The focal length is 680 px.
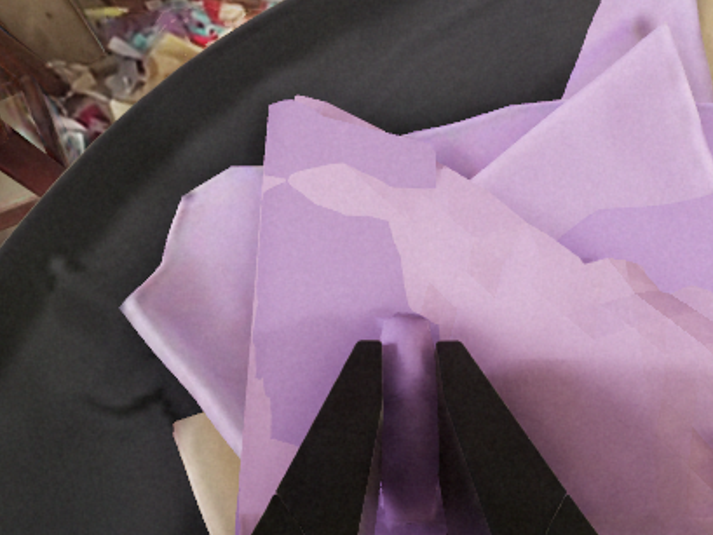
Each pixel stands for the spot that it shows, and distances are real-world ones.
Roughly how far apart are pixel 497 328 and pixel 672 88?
63 mm

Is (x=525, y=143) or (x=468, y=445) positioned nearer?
(x=468, y=445)

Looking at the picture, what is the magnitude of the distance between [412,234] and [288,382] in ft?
0.118

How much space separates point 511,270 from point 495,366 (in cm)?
1.8

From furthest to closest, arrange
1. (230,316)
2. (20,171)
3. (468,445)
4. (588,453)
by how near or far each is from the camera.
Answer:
1. (20,171)
2. (230,316)
3. (588,453)
4. (468,445)

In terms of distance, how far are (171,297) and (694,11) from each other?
132 mm

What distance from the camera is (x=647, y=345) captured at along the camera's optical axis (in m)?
0.118

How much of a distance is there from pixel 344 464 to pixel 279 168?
0.069 m

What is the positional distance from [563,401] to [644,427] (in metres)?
0.013

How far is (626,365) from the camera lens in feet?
0.384

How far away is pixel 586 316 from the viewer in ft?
0.399

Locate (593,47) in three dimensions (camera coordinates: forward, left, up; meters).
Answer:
(0.157, -0.055, 0.051)

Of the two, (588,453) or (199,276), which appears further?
(199,276)

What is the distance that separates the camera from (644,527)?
0.356 ft

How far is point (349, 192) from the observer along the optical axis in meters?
0.134

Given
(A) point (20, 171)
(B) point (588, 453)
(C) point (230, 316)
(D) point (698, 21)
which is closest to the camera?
(B) point (588, 453)

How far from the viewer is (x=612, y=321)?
120 mm

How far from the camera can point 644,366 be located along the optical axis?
0.382ft

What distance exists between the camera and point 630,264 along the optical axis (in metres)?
0.127

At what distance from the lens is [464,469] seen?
8.8cm

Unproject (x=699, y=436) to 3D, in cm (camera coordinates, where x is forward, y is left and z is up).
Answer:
(11.4, -5.8, -2.9)

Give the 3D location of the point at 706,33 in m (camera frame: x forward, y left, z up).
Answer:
(0.155, -0.080, 0.054)

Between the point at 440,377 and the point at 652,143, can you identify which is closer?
the point at 440,377
